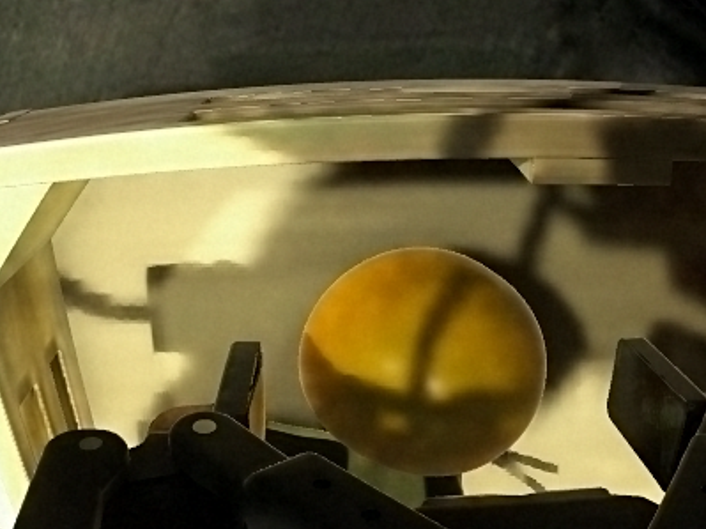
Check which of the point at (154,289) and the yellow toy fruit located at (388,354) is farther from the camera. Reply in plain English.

The point at (154,289) sits farther back.

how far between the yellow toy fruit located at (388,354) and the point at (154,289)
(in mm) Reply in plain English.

About 82 millimeters.

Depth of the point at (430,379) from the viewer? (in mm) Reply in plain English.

Somewhere near 148 millimeters.

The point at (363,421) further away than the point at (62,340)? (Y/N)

N

